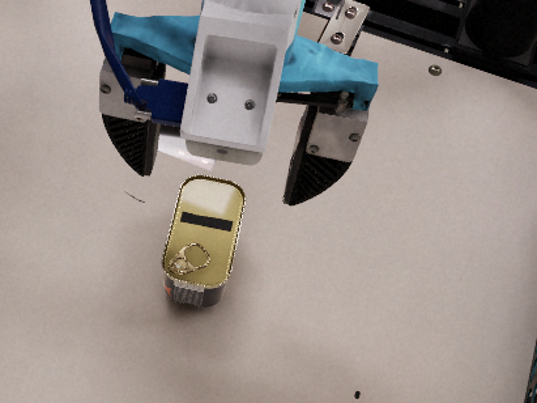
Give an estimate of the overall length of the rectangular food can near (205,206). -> 10.8 cm or so.
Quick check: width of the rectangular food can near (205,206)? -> Close to 5.5 cm.
